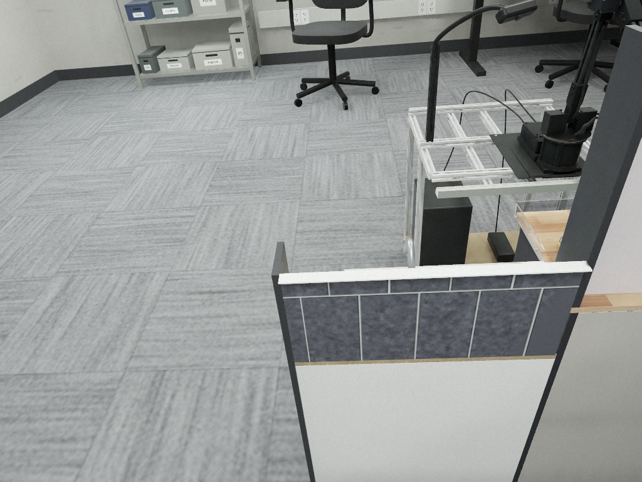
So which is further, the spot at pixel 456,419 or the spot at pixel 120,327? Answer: The spot at pixel 120,327, I'd say.
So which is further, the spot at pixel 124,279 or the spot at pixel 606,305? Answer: The spot at pixel 124,279, I'd say.
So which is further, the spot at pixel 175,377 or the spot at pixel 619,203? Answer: The spot at pixel 175,377, I'd say.
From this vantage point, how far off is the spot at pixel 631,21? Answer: 0.801 m, roughly.
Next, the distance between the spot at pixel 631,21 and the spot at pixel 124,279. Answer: Looks like 1.800 m.
